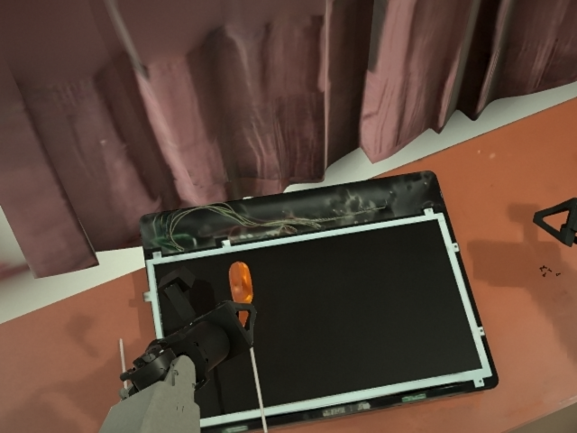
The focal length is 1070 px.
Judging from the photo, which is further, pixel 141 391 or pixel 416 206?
pixel 416 206

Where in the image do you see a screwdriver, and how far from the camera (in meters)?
(238, 290), 1.480 meters

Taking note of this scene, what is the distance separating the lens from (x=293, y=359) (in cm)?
153.2

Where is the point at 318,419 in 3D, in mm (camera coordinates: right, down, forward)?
(42, 283, 1496)

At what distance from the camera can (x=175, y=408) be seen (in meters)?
1.23

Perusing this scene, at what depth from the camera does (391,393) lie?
1.51 meters

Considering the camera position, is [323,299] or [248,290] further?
[323,299]

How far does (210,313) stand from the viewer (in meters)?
1.39

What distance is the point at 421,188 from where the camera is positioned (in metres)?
1.69

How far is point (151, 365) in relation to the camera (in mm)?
1270

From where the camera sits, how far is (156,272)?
62.68 inches

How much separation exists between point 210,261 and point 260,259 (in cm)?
7.5

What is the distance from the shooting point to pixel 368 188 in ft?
5.53

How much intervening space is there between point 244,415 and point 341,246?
11.90 inches

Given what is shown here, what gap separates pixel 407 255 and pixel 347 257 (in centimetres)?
9.2

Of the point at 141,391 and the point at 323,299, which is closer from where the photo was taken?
the point at 141,391

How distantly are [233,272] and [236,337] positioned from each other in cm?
13.7

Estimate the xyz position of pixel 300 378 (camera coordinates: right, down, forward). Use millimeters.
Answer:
(17, 230, 1519)
